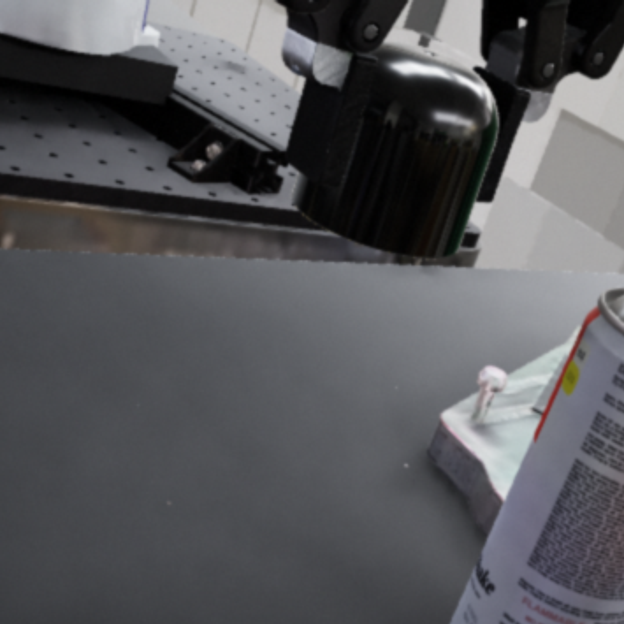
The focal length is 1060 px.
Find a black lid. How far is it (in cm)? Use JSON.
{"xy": [420, 185], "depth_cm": 29.0}
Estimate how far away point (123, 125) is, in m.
0.720
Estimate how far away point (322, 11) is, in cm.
26.5
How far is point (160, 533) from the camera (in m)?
0.377
